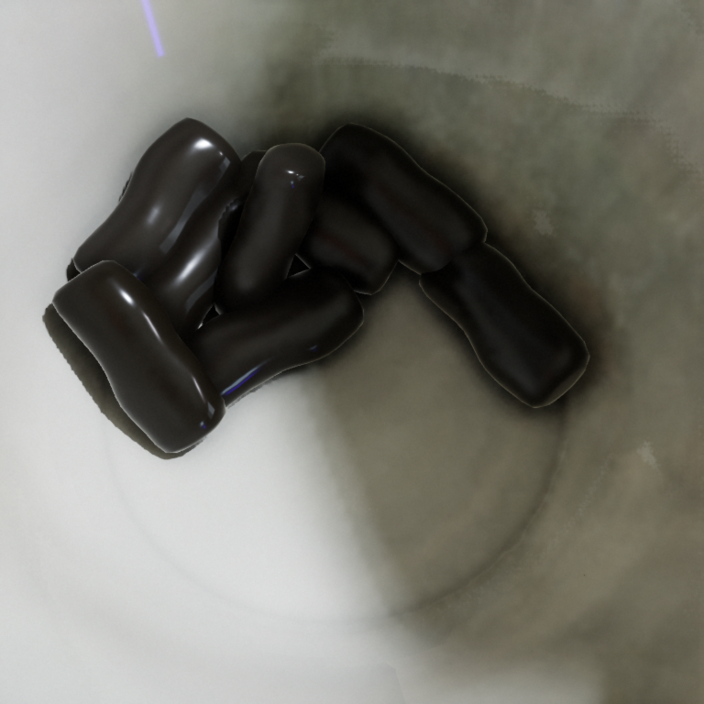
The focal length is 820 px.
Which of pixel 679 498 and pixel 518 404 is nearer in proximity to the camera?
pixel 679 498

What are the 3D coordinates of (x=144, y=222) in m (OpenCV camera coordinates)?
(-0.041, -0.025, 0.161)

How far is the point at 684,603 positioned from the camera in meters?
0.111

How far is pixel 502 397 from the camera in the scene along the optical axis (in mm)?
170

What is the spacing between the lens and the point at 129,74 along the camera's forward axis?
15.7cm

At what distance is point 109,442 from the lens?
16.6 centimetres

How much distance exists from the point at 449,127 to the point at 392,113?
1.3 centimetres

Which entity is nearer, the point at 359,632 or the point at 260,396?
the point at 359,632

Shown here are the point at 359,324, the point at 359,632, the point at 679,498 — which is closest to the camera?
the point at 679,498

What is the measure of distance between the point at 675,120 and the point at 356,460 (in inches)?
3.37

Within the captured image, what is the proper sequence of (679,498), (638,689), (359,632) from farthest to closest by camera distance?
(359,632)
(679,498)
(638,689)

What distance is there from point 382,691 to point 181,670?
0.032m

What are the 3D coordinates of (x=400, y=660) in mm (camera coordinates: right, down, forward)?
(8, 53, 141)

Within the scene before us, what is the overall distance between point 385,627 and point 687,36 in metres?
0.113

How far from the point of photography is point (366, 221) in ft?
0.561

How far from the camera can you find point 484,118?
16.8 cm

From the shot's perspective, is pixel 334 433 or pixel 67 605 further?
pixel 334 433

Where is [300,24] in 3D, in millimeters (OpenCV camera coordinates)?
(-10, -64, 161)

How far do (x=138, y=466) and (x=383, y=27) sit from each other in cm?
9.9

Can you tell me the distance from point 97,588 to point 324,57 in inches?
4.34

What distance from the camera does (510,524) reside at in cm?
15.9

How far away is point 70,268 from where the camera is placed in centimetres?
16.7

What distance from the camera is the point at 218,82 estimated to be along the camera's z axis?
0.548 feet
